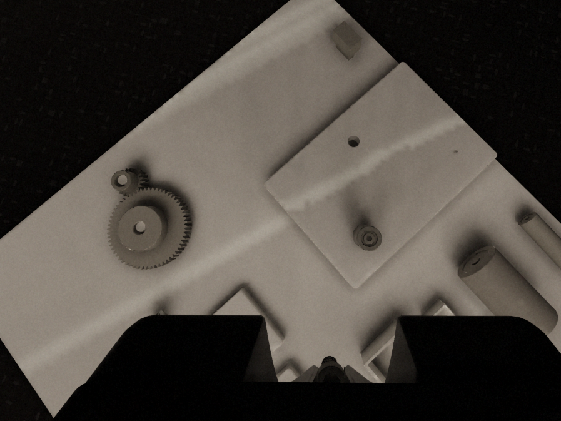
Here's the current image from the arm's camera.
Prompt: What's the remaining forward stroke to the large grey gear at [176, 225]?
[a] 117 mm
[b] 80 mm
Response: a

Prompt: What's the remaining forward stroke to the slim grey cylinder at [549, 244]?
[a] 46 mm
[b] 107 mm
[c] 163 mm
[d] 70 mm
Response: b

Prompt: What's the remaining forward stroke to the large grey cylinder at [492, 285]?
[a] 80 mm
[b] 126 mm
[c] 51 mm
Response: a

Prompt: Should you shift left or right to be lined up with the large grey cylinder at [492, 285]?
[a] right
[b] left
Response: a

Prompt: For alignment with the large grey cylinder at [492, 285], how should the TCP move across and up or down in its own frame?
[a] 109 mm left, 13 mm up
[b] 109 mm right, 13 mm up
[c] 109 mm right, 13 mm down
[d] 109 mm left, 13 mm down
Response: c

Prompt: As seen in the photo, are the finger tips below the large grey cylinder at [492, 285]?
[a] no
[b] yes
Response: b

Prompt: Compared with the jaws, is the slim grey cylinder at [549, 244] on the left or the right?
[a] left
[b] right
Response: b

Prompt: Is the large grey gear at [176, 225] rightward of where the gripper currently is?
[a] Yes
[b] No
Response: b

